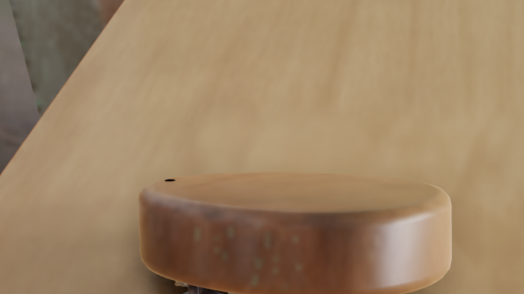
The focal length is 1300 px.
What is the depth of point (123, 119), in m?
0.360
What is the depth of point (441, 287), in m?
0.290
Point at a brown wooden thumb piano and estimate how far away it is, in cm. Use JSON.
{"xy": [296, 217], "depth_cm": 25.0}
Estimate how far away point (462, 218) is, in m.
0.316
